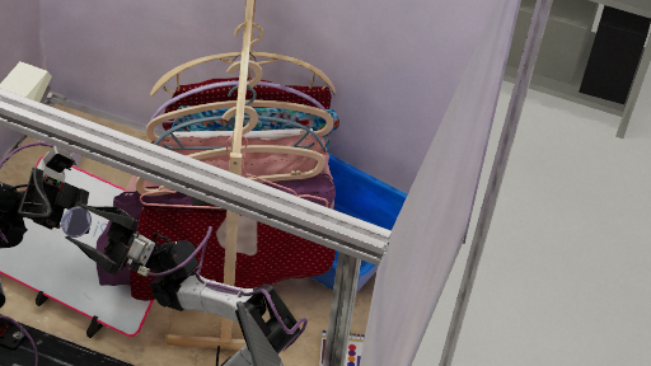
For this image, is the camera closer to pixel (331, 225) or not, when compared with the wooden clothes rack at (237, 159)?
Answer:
yes
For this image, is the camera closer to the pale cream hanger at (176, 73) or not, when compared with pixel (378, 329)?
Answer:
no
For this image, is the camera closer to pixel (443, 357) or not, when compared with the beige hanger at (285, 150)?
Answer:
no
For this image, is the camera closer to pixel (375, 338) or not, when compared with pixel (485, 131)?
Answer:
yes
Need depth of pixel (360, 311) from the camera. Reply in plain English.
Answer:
It's about 3.02 metres away.
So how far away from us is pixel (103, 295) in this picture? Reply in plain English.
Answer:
The camera is 2.88 metres from pixel (103, 295).
